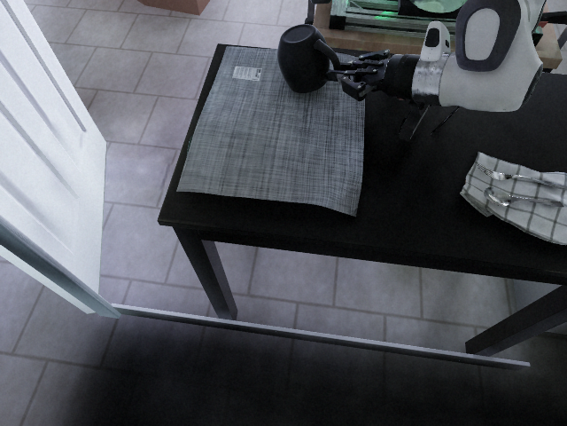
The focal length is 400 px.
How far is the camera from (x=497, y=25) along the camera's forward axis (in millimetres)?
558

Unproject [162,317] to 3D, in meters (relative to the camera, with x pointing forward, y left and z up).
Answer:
(1.334, 0.407, -0.350)

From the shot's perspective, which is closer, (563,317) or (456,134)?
(456,134)

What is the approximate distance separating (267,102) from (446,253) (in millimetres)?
467

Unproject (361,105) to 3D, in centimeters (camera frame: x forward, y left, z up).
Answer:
(84.9, -16.6, 23.0)

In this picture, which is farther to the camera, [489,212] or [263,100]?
[263,100]

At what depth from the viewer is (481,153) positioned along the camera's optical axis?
0.780 m

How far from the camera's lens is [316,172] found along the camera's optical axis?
73.4 cm

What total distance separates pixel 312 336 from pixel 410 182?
703 mm

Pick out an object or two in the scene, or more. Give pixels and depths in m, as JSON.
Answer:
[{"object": "gray placemat", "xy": [231, 136], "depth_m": 0.771}, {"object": "fork", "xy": [485, 170], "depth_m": 0.730}, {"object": "spoon", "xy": [497, 197], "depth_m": 0.704}, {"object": "black cup", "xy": [306, 68], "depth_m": 0.787}]

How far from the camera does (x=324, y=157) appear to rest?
0.756 meters

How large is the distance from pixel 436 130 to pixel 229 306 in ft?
2.530

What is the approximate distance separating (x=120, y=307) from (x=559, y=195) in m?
1.240

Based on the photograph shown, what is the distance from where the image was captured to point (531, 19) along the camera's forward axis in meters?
0.597

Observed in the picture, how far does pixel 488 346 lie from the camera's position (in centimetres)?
116.4

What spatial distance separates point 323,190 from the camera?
27.95 inches

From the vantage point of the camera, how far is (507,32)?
1.834 ft

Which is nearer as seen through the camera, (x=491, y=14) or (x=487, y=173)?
(x=491, y=14)
